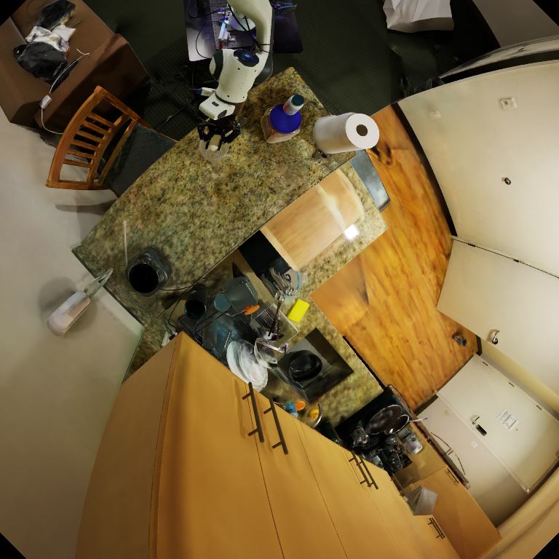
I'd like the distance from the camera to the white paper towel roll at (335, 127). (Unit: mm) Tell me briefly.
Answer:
Maybe 789 mm.
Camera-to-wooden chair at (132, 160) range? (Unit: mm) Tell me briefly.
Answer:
About 1110 mm from the camera.
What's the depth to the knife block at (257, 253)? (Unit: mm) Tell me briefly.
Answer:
It's roughly 1066 mm from the lens.
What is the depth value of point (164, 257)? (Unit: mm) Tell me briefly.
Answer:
The depth is 1016 mm.
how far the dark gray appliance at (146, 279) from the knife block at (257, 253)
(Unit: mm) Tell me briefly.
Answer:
Close to 462 mm.
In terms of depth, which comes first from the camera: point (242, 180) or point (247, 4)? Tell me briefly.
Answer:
It's point (247, 4).
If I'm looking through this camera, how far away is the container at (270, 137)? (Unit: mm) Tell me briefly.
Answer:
The container at (270, 137) sits about 872 mm away.
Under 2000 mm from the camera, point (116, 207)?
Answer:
yes
